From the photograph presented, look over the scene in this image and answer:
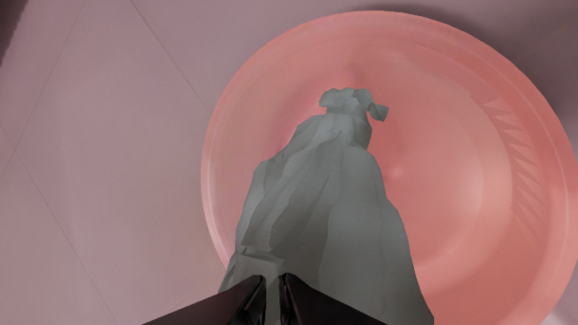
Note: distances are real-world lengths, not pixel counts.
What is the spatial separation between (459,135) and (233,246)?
219 mm

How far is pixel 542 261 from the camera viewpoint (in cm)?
20.1

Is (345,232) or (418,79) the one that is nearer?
(345,232)

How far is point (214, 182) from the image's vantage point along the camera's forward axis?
308mm

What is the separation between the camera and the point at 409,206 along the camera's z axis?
304 millimetres

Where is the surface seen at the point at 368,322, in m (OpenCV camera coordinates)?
(0.017, 0.035, 0.075)

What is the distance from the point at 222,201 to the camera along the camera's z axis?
31.6 cm

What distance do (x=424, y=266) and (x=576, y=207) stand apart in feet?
0.48

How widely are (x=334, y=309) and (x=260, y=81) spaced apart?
0.22 metres

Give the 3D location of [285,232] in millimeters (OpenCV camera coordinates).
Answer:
(-2, 32, 155)

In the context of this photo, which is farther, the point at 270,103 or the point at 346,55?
the point at 270,103

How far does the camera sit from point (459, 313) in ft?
0.84

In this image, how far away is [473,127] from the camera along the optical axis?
0.877 feet

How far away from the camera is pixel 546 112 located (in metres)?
0.18

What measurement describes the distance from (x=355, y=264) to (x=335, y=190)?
0.04 meters

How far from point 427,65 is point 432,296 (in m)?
0.19

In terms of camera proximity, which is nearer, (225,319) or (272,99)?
(225,319)

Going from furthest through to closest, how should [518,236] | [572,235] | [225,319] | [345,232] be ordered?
[518,236]
[572,235]
[345,232]
[225,319]

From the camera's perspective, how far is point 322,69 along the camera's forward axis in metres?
0.29

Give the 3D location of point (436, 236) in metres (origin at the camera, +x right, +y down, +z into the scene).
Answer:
(0.129, 0.065, 0.298)

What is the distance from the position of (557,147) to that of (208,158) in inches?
9.66

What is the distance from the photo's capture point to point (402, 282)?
160 millimetres

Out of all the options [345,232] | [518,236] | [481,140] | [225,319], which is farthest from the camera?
[481,140]
